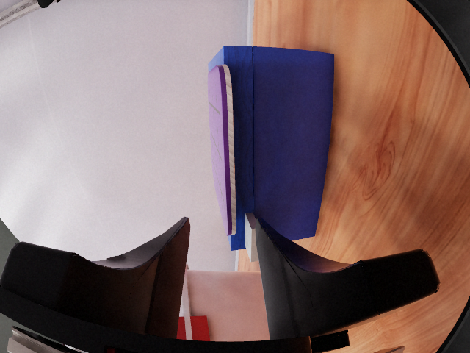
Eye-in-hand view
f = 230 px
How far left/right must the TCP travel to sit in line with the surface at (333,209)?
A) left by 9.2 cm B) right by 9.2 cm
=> B
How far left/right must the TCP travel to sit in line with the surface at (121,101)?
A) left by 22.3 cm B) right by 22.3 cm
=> A
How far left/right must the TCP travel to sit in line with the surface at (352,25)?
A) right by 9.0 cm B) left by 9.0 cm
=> A
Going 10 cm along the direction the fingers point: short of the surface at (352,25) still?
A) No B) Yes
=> A
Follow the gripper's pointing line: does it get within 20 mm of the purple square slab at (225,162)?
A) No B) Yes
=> A
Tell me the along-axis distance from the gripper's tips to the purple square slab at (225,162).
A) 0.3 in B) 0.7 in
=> B
